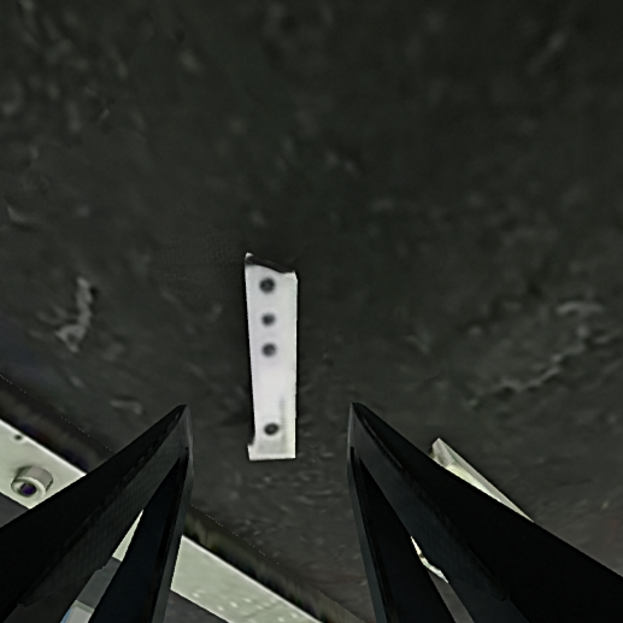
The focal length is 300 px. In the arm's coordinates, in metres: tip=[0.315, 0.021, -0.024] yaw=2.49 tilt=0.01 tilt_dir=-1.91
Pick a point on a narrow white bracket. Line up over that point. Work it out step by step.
Narrow white bracket: at (272, 331)
Going straight down, the gripper lands at: (268, 378)
Error right in the picture ≈ 0.002 m
Error up in the picture ≈ 0.019 m
Picture right, in the arm's axes = (cos(yaw), sin(yaw)) = (cos(2.49), sin(2.49)) = (-0.795, 0.606)
Picture up, in the arm's axes = (-sin(yaw), cos(yaw)) = (-0.606, -0.795)
Move = error right * picture right + error up * picture up = 0.002 * (-0.795, 0.606) + 0.019 * (-0.606, -0.795) = (-0.013, -0.014) m
Target = tip + move = (0.315, 0.021) + (-0.013, -0.014) = (0.302, 0.007) m
Length of the move = sqrt((-0.013)^2 + (-0.014)^2) = 0.019 m
Already lined up (within 0.02 m)? 0.019 < 0.02, so yes
